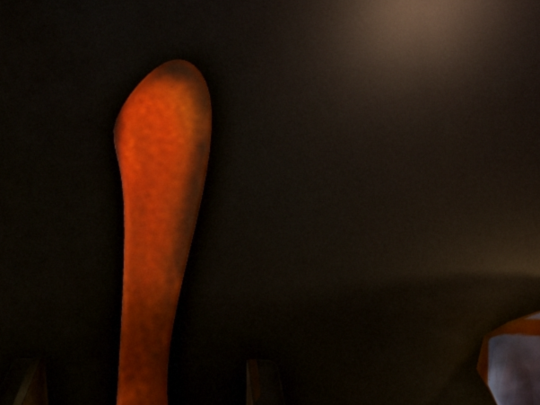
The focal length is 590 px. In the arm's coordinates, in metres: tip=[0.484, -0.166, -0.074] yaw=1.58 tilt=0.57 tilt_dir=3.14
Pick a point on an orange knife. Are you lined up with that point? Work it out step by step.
Orange knife: at (169, 178)
Going straight down, the gripper lands at: (151, 388)
Gap right in the picture ≈ 0.003 m
Gap up in the picture ≈ 0.053 m
Picture right, in the arm's axes = (cos(yaw), sin(yaw)) = (cos(1.58), sin(1.58)) = (-0.009, 1.000)
Picture up, in the arm's axes = (-sin(yaw), cos(yaw)) = (-1.000, -0.009)
Move = gap right × picture right + gap up × picture up = 0.003 × (-0.009, 1.000) + 0.053 × (-1.000, -0.009) = (-0.053, 0.003) m
Goal = tip + move = (0.484, -0.166) + (-0.053, 0.003) = (0.431, -0.163) m
Distance to move = √((-0.053)² + 0.003²) = 0.053 m
Lined up (within 0.02 m)? 0.053 ≥ 0.02, so no
